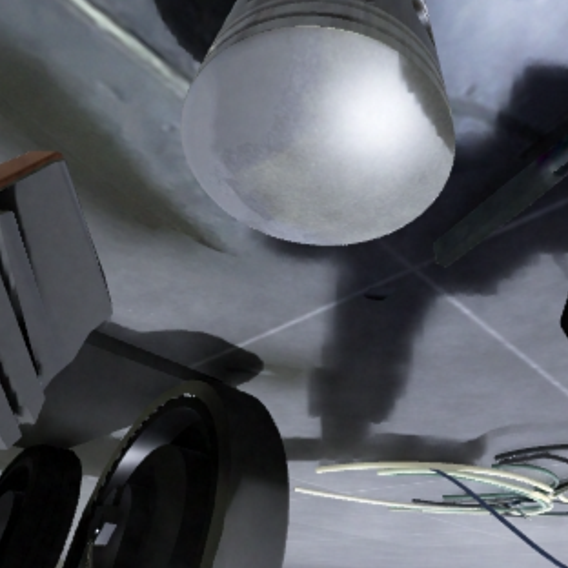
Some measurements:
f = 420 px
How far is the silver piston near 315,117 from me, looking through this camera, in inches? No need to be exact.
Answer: About 3 inches.
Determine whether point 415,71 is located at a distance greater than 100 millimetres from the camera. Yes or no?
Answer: No.
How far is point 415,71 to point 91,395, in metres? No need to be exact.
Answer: About 0.39 metres.
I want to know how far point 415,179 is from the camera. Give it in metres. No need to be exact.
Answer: About 0.08 metres.
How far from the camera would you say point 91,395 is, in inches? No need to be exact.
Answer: About 15 inches.
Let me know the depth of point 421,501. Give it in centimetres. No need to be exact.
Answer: About 68 centimetres.
